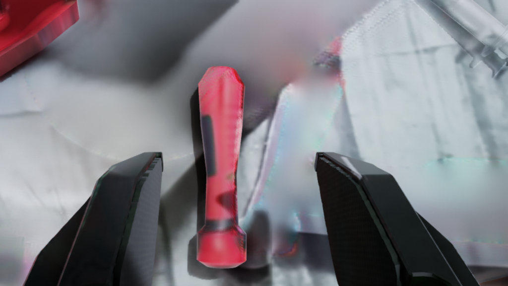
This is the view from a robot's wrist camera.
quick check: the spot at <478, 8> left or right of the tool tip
right
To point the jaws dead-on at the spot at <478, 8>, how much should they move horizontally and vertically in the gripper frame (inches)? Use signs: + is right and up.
[3.6, 1.1]
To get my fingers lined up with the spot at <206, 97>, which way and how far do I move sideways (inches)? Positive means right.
-0.4
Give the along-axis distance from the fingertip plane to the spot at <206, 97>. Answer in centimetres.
3.0
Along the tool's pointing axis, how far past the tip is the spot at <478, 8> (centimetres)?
5.6
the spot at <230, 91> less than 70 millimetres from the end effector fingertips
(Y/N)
Y
